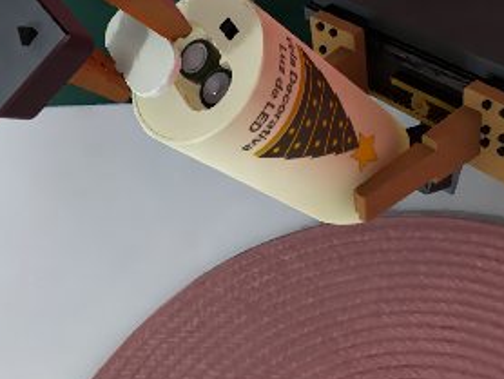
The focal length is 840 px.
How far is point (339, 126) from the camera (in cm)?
28.4
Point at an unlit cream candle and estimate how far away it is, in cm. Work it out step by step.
Position in the image: (316, 156)
Edges: (240, 180), (308, 45)
Size in the image = sqrt((308 - 240)^2 + (180 - 45)^2) = 151 px
Physical size ≈ 5.0 cm
Depth = focal length * physical size / size in the image = 840 * 5.0 / 151 = 27.8 cm
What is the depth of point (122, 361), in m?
0.420
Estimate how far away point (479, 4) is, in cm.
34.6
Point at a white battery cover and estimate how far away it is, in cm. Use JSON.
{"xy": [135, 49], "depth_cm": 24.5}
